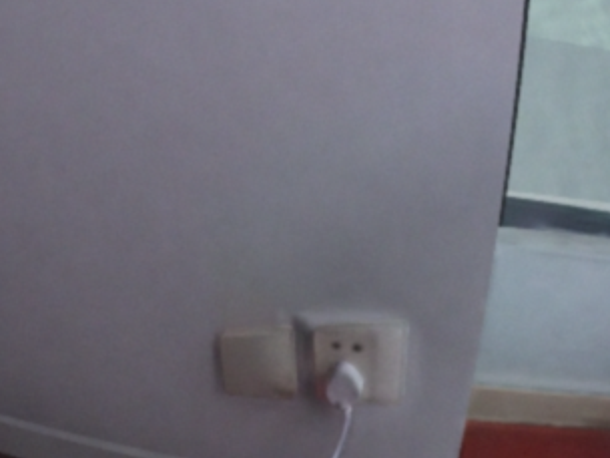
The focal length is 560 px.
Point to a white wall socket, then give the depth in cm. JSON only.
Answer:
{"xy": [344, 382], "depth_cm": 43.6}

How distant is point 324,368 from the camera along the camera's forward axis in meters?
0.465

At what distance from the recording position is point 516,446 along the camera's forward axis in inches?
26.19

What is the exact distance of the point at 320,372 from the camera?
468mm

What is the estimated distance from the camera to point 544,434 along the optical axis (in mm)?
678
